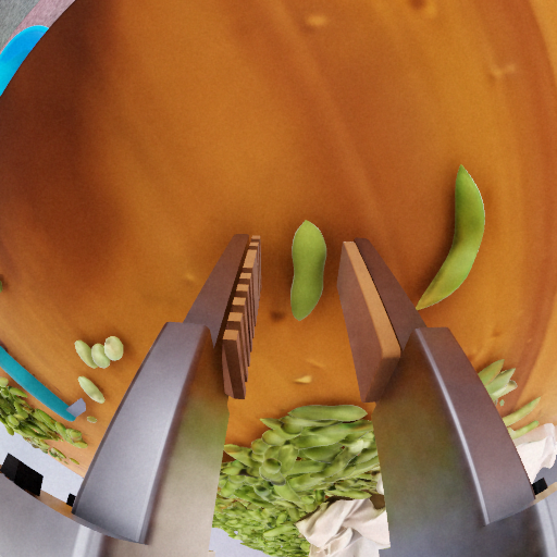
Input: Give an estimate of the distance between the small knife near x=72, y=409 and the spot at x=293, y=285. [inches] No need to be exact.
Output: roughly 8in
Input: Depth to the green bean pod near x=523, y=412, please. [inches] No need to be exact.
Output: roughly 5in
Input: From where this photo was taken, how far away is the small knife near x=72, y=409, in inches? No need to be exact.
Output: roughly 6in
